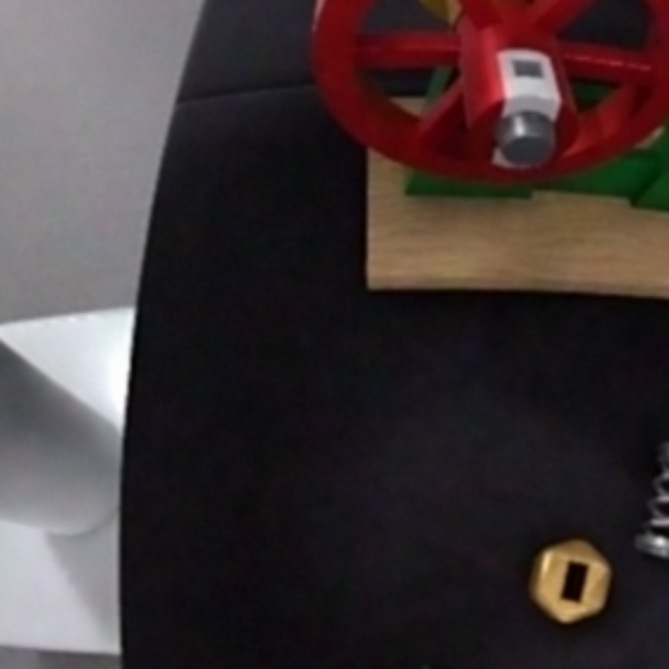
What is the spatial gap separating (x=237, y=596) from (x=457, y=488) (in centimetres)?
8.7

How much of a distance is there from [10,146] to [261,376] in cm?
153.8

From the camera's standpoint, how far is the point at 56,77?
145.6cm

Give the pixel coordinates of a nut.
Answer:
[596, 588]

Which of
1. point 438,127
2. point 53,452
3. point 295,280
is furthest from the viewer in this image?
point 53,452

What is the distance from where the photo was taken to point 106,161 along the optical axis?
4.178 ft

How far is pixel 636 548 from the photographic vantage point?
0.17 metres

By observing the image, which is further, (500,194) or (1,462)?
(1,462)

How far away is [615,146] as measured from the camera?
0.15 meters

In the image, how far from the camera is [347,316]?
22.0cm

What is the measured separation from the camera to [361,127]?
159 mm

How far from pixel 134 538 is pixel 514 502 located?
140 mm

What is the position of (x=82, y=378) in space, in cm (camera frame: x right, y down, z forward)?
(-35.2, 5.0, 74.8)

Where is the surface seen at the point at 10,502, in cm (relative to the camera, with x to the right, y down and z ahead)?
(-31.7, 14.6, 47.6)

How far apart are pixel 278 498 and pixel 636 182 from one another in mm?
187

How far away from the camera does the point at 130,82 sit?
1.39 meters

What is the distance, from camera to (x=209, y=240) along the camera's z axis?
241mm
